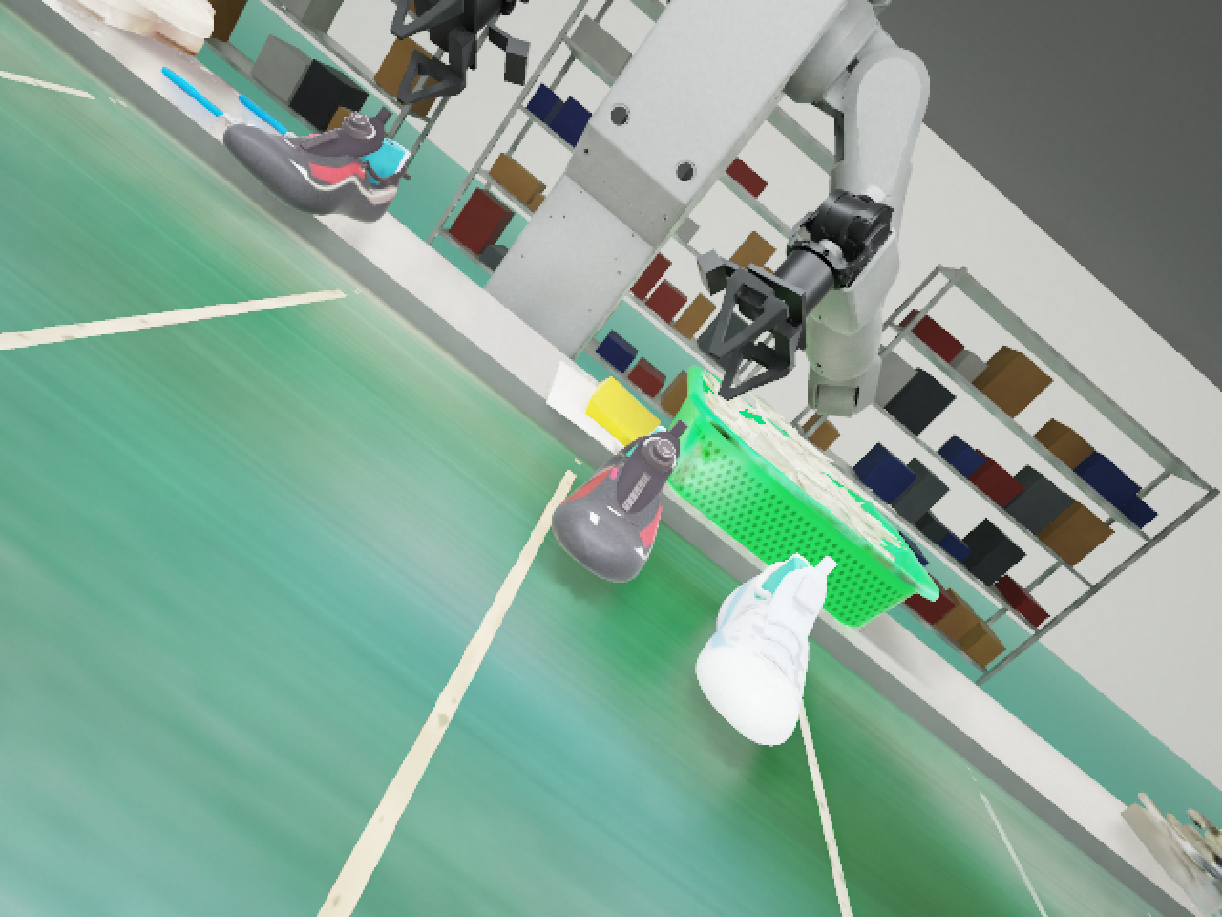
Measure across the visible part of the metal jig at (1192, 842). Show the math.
Real size ≈ 9.5 cm
Edge pixels: (1162, 869), (1214, 824)
Size in pixels = √((1214 - 1162)² + (869 - 824)²) = 69 px
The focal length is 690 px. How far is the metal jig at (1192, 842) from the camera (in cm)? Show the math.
Depth = focal length × real size / size in pixels = 690 × 9.5 / 69 = 95.0 cm
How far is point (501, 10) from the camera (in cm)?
81.9
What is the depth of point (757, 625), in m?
0.59
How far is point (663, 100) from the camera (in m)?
0.95
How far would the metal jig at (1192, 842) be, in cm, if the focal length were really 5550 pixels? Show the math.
Depth = focal length × real size / size in pixels = 5550 × 9.5 / 69 = 764.1 cm
